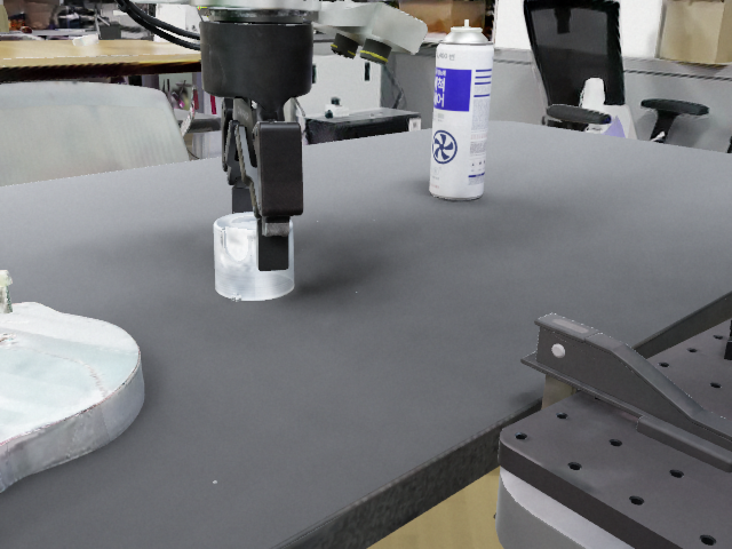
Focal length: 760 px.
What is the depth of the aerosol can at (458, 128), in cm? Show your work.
Physical span ~ 19.1 cm
Opposite edges: (453, 202), (467, 19)
Span in the image = sqrt((467 - 453)**2 + (202 - 19)**2) = 184 px
Distance = focal length * physical span / span in the image = 760 * 19.1 / 184 = 78.9 cm
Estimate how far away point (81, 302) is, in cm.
53.7
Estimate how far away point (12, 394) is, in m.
0.37
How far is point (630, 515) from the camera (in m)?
0.30
